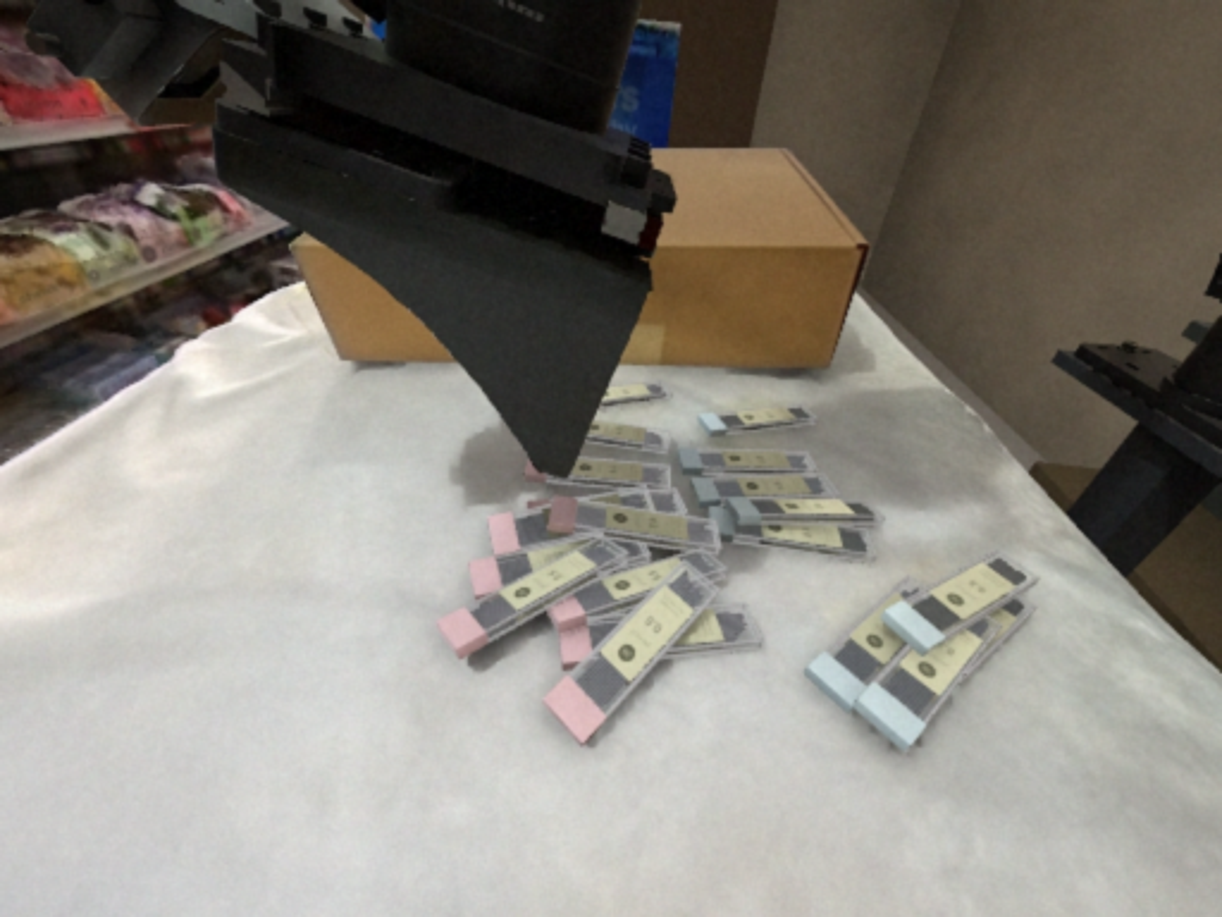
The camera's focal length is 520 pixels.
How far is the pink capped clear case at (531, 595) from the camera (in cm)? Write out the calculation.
Physical span ≈ 7.4 cm
Edges: (446, 641), (622, 547)
Apparent span = √((622 − 446)² + (641 − 547)²) = 200 px
Depth = focal length × physical span ÷ apparent span = 520 × 7.4 ÷ 200 = 19.2 cm
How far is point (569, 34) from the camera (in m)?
0.109
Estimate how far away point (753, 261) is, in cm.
31.7
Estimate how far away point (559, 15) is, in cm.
10.6
